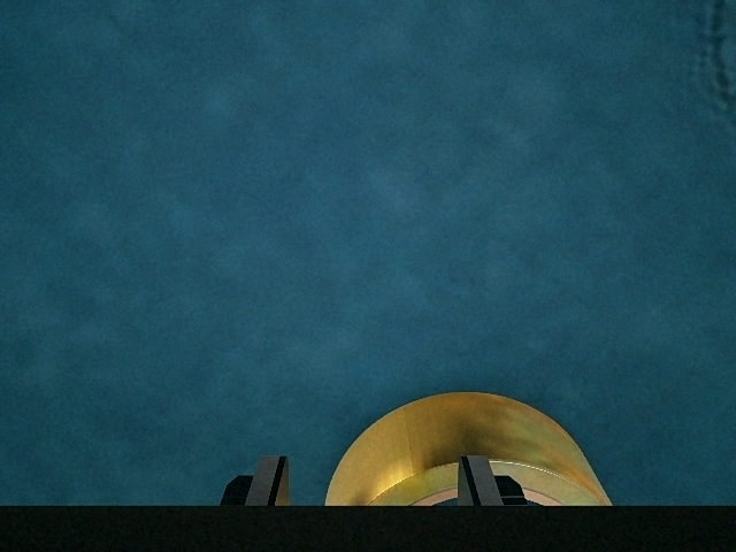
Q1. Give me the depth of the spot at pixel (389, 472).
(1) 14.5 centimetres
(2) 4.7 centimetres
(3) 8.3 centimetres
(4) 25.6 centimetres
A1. (4) 25.6 centimetres

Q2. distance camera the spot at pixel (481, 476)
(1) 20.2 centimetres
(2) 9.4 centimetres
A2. (1) 20.2 centimetres

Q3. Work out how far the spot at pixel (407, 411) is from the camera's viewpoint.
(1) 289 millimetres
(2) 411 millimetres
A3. (1) 289 millimetres

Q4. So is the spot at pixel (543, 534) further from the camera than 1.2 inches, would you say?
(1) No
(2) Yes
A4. (2) Yes

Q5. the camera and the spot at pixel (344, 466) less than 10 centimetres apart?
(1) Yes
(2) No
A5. (2) No

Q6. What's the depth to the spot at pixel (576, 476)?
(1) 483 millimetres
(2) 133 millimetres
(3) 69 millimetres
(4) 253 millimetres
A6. (4) 253 millimetres

